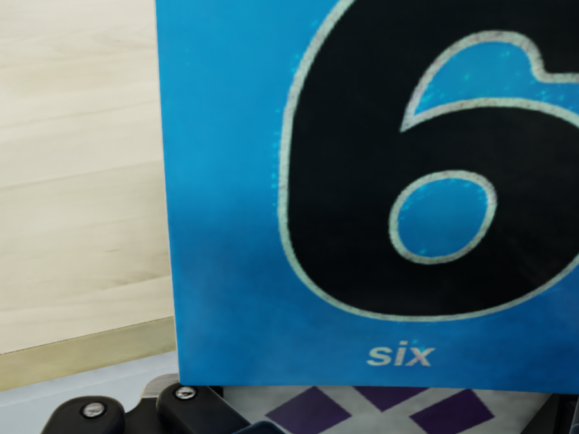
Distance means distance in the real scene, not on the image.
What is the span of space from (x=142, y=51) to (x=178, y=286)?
1.113 feet

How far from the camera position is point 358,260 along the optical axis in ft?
0.29

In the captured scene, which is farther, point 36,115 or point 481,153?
point 36,115

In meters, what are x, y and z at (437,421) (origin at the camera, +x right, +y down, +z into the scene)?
(0.038, 0.053, 0.132)

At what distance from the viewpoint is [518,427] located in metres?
0.14

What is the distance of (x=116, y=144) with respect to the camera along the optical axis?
1.029 feet

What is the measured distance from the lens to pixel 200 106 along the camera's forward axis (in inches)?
2.85

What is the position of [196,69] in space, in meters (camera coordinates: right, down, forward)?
(-0.013, -0.020, 0.070)

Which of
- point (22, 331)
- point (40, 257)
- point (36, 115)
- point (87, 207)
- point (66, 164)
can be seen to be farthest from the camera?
point (36, 115)

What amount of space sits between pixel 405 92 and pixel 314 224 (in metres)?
0.03

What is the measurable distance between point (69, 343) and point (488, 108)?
211 millimetres

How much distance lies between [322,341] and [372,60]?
0.05 m

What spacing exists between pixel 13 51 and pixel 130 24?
0.09 metres

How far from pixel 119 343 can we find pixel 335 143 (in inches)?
7.74

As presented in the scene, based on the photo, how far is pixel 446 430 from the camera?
0.14 m

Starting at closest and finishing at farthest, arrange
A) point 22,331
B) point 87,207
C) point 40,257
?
point 22,331 < point 40,257 < point 87,207

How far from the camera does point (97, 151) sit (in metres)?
0.31

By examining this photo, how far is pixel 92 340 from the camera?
230 mm

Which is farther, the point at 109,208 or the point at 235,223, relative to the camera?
the point at 109,208

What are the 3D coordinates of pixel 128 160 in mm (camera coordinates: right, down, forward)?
(-96, -34, 305)

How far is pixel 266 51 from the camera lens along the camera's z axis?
0.07 metres

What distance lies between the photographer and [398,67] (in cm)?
7.2

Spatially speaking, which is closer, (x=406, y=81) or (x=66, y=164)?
(x=406, y=81)
